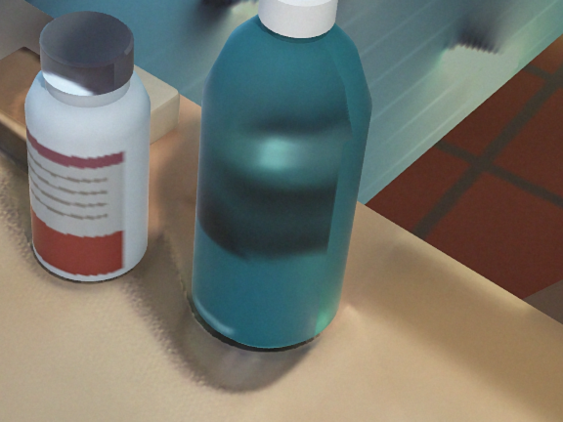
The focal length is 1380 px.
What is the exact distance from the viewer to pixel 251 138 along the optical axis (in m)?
0.586

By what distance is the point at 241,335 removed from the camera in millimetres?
669

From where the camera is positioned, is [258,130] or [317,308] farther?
[317,308]

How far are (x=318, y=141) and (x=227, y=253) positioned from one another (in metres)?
0.082

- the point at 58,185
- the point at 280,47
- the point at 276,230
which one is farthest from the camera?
the point at 58,185

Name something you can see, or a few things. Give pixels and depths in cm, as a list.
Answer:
- teal bottle (281, 197): 60.4 cm
- white bottle (81, 170): 64.8 cm

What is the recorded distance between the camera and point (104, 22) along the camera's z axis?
2.100 ft

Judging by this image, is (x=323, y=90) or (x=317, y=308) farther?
(x=317, y=308)

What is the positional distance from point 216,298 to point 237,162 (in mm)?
91

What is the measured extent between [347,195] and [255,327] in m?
0.086

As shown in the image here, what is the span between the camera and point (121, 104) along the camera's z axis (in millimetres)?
641

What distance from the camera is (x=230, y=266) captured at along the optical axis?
64.2 cm

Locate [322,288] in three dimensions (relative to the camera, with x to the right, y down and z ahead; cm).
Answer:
(1.9, 3.7, 65.6)

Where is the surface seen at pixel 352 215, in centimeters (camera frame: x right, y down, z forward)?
(3.3, 0.2, 64.4)

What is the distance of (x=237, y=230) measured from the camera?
0.624 meters

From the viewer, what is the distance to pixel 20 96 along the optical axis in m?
0.752

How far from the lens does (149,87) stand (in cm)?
78.1

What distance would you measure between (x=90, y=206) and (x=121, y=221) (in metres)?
0.021
